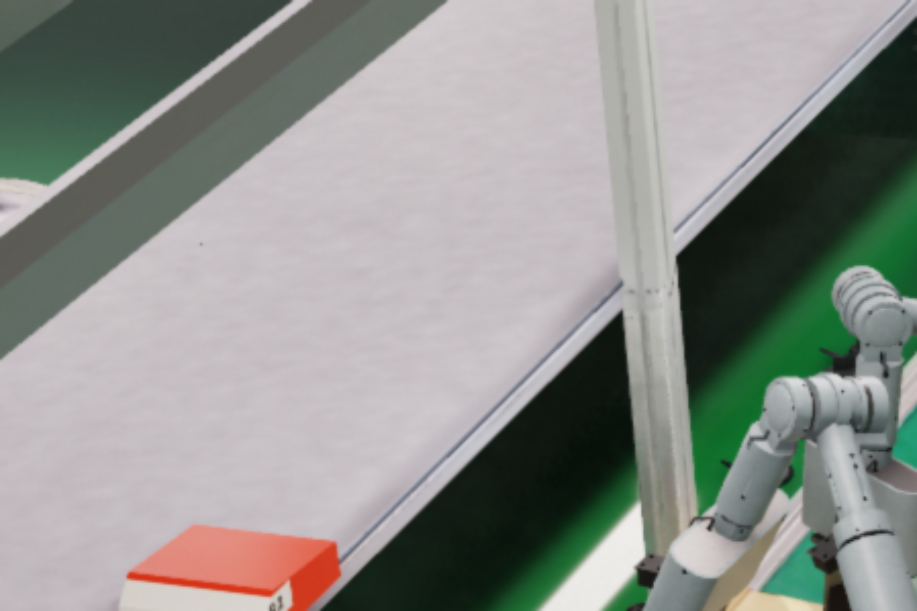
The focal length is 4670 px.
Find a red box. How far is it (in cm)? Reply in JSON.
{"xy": [252, 573], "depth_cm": 367.9}
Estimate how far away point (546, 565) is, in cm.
464.3
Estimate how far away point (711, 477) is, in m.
4.792
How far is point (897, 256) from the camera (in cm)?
526.7
